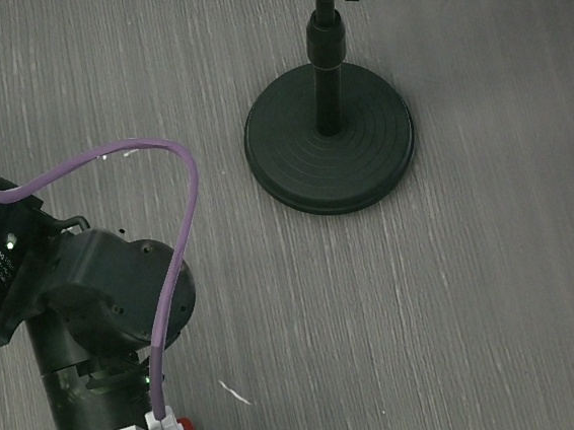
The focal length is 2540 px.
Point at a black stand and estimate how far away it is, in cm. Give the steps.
Pixel: (333, 110)
Edge pixels: (273, 81), (410, 163)
Size in the image = √((410 − 273)² + (163 − 81)²) = 160 px
True size ≈ 10.6 cm
Distance = focal length × true size ÷ size in the image = 2540 × 10.6 ÷ 160 = 168.3 cm
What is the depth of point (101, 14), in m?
1.724
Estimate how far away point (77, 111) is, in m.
1.691
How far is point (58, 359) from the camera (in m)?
1.430
